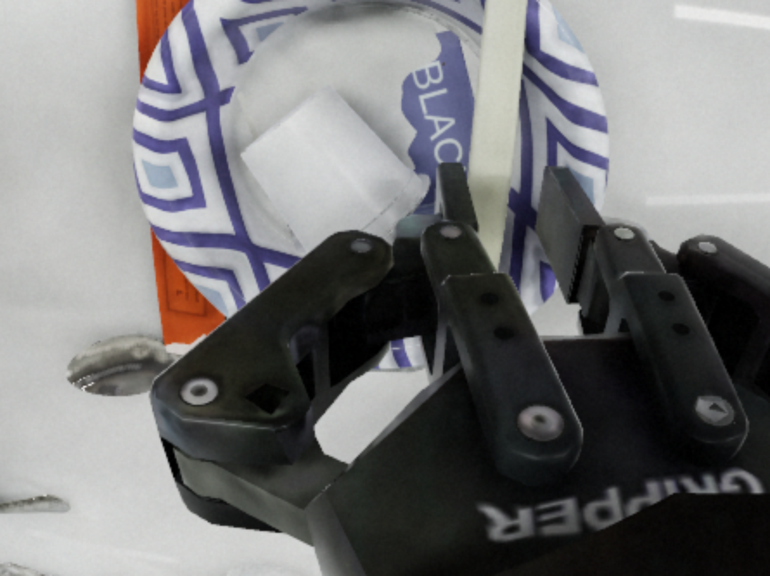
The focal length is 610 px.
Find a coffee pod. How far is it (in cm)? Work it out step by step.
Location: (293, 158)
Opposite edges: (284, 219), (380, 139)
Size in pixels = √((380 − 284)² + (219 − 139)²) = 125 px
Physical size ≈ 3.9 cm
Depth = focal length × physical size / size in pixels = 610 × 3.9 / 125 = 19.0 cm
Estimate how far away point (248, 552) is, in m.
0.354
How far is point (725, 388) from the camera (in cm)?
7.6
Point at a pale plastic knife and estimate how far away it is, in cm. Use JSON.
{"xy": [492, 206], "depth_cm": 18.8}
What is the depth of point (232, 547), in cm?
35.2
